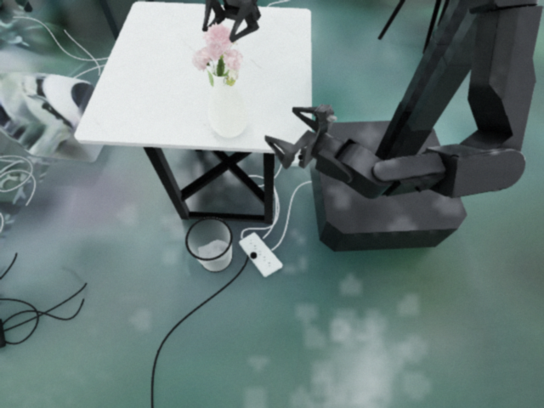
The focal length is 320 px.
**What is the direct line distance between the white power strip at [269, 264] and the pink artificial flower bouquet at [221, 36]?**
approximately 1.01m

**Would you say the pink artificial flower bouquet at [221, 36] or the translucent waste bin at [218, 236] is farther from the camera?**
the translucent waste bin

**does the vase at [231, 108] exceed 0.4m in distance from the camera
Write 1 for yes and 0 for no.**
1

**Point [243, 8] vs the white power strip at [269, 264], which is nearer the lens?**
point [243, 8]

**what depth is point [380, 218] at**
approximately 1.36m

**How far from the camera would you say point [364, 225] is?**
approximately 1.35m

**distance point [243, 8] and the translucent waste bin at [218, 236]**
approximately 1.02m

